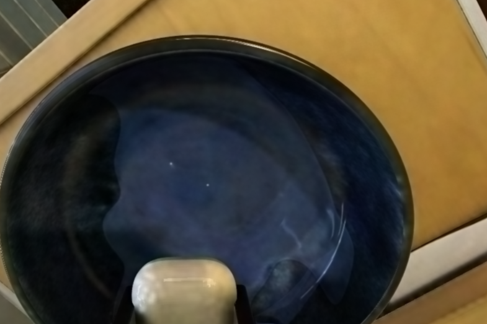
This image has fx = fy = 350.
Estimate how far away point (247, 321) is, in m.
0.131
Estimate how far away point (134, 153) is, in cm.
20.2
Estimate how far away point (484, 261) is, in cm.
22.9
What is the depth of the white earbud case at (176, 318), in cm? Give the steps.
True size ≈ 4.1 cm
Edge pixels: (135, 318), (233, 318)
Apparent size = 233 − 135 = 98 px
Distance from the camera = focal length × true size / apparent size = 350 × 4.1 / 98 = 14.6 cm
